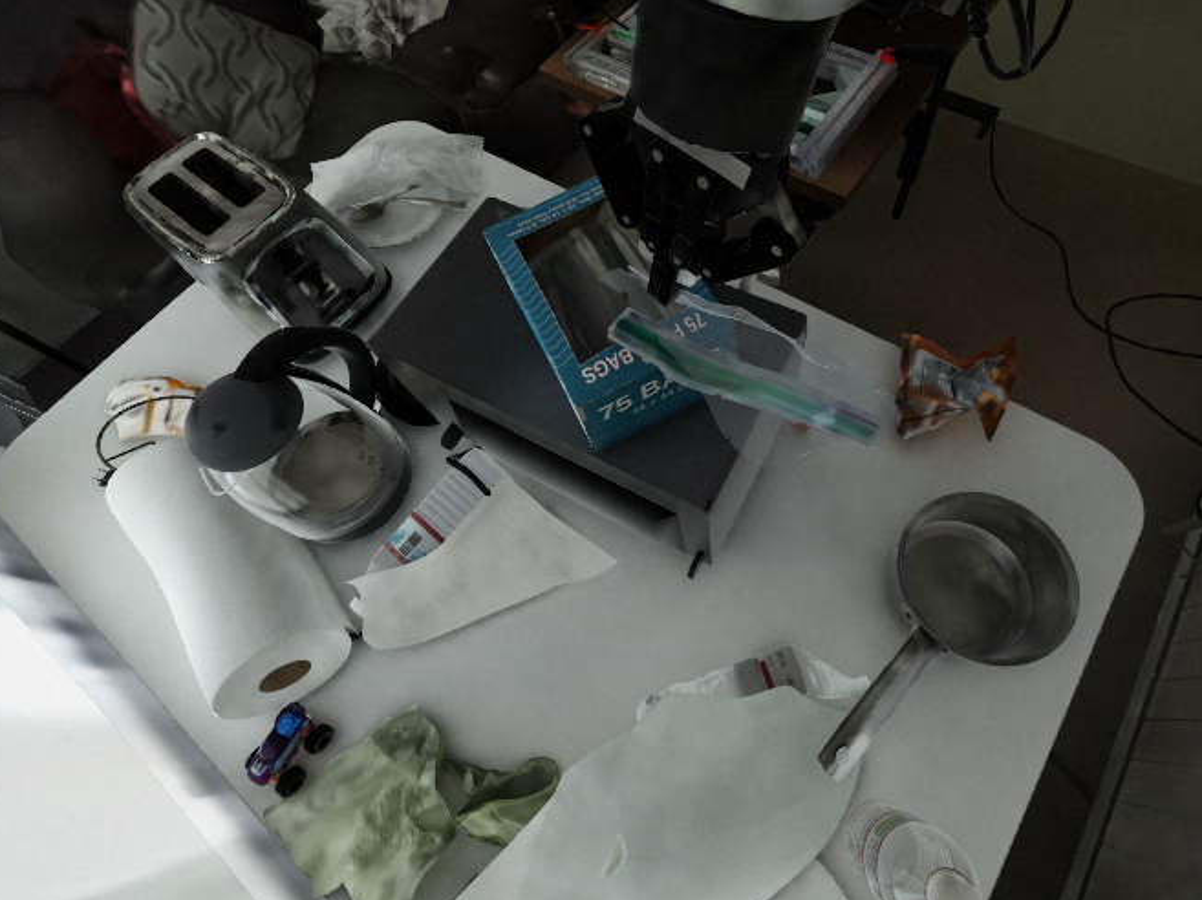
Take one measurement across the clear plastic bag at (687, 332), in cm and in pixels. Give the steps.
True span ≈ 16.7 cm
Edge pixels: (603, 274), (843, 442)
Apparent span = √((843 − 603)² + (442 − 274)²) = 293 px
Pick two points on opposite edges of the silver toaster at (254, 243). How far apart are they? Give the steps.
True span ≈ 15.7 cm
Edge pixels: (212, 291), (303, 190)
Apparent span = √((303 − 212)² + (291 − 190)²) = 136 px
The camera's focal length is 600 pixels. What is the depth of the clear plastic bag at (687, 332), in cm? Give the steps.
Depth = focal length × true span ÷ apparent span = 600 × 16.7 ÷ 293 = 34.2 cm
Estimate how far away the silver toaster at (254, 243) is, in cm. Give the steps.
Depth = focal length × true span ÷ apparent span = 600 × 15.7 ÷ 136 = 69.3 cm
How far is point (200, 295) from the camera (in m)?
0.879
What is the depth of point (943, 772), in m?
0.543
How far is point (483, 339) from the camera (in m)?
0.543
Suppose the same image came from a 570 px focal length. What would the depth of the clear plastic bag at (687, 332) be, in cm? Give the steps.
Depth = focal length × true span ÷ apparent span = 570 × 16.7 ÷ 293 = 32.5 cm
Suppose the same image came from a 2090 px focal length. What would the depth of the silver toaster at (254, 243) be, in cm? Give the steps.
Depth = focal length × true span ÷ apparent span = 2090 × 15.7 ÷ 136 = 241.3 cm
